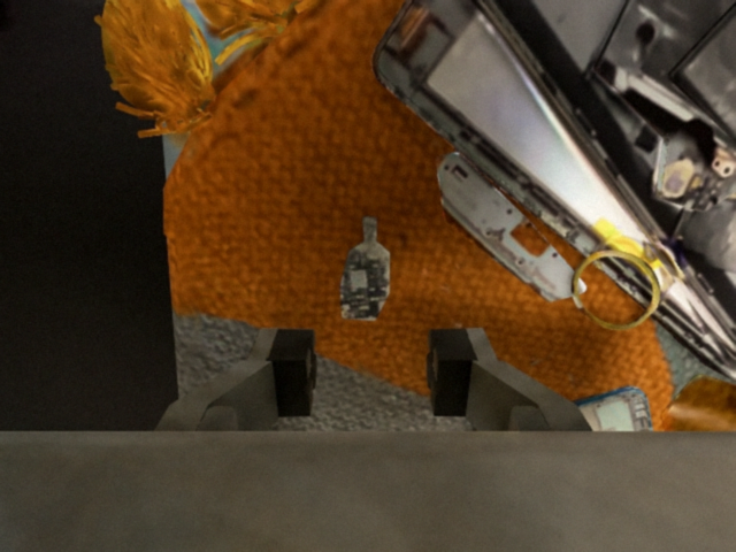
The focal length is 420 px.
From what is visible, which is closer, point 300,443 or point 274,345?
point 300,443

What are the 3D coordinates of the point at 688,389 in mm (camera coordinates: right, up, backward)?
(122, -43, -161)

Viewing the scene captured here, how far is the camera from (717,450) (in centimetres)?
6.6

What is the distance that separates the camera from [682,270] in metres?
0.132

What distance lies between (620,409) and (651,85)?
11.7cm

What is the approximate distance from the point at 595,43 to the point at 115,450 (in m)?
0.135

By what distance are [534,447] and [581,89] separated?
92 millimetres

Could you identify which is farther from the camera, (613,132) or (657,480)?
(613,132)

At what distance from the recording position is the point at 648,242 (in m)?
0.130

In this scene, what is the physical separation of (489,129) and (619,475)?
0.092 meters

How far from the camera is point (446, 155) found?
12.6cm

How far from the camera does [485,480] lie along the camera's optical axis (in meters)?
0.061

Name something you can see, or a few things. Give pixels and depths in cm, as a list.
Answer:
- small circuit board (359, 303): 14.6 cm
- yellow rubber band (650, 273): 13.2 cm
- light grey bracket (496, 234): 13.6 cm

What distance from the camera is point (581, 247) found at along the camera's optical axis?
0.134 m

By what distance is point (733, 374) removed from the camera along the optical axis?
0.156 metres

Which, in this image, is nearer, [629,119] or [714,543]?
[714,543]

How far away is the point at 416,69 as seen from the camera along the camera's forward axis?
0.114m

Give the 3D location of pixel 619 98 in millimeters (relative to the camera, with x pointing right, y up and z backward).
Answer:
(66, 47, -112)
